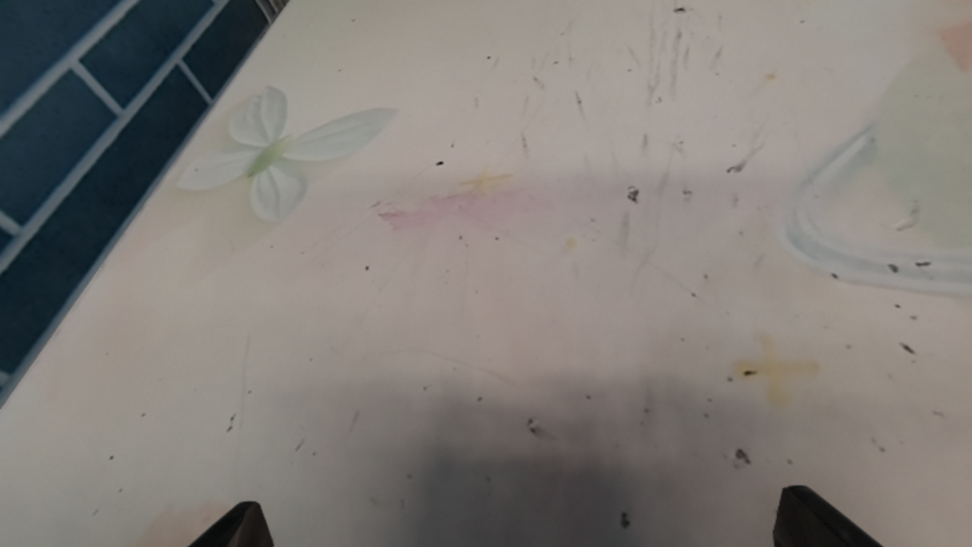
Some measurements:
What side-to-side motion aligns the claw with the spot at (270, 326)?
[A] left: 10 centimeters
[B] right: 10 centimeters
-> [A] left: 10 centimeters
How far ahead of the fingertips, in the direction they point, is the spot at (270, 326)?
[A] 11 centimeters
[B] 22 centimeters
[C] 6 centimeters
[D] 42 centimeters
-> [A] 11 centimeters
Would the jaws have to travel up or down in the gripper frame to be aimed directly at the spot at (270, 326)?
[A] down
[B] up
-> [A] down
